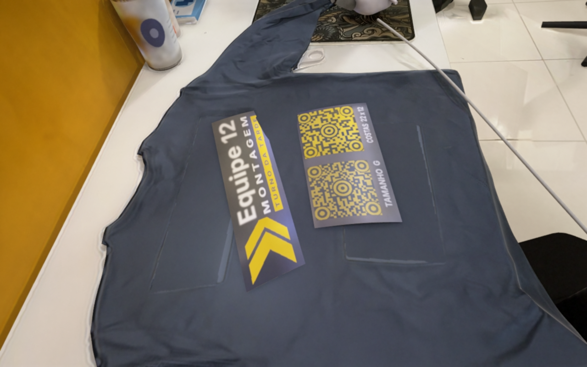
the white tumbler at (146, 18) camera depth (centimetres): 63.9
the spot at (267, 191) camera depth (centimetres): 52.0
the spot at (366, 137) camera depth (centimetres): 56.1
the spot at (409, 308) camera depth (centimetres): 41.0
